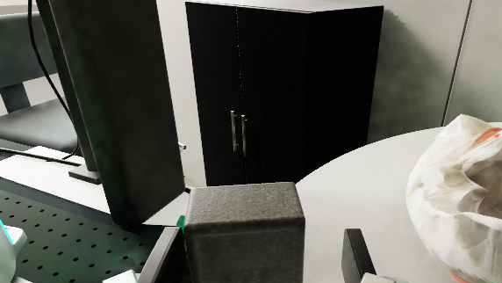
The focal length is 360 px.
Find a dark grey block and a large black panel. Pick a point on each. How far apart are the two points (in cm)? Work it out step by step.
Dark grey block: pixel (223, 232), depth ~ 14.4 cm
Large black panel: pixel (143, 162), depth ~ 46.0 cm
Offset across the image ~ 15.8 cm
Depth offset = 46.0 - 14.4 = 31.6 cm
Straight-line distance = sqrt(offset across the image**2 + depth offset**2) = sqrt(15.8**2 + 31.6**2) = 35.3 cm
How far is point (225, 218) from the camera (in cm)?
14.6
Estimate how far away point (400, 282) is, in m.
0.128
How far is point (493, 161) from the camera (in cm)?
34.5
